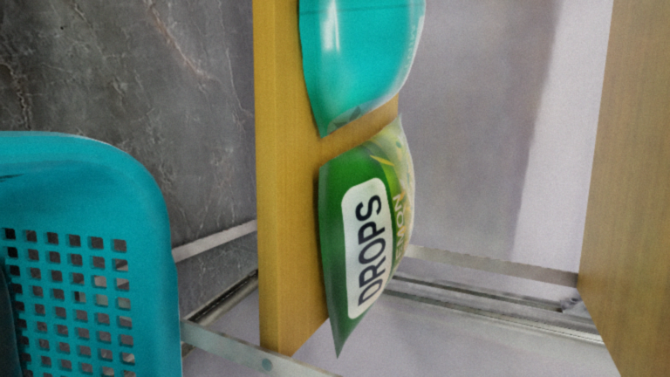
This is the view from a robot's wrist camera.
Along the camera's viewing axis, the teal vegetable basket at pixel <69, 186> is 16 centimeters out.
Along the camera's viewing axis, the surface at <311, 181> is 19 centimeters out.
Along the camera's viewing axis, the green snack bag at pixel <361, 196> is 20 centimeters out.
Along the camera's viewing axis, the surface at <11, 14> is 20 centimeters out.
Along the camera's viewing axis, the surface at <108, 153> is 15 centimeters out.
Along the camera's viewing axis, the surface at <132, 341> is 29 centimeters out.
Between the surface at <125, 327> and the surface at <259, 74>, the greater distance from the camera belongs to the surface at <125, 327>.
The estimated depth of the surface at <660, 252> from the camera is 16 centimeters.
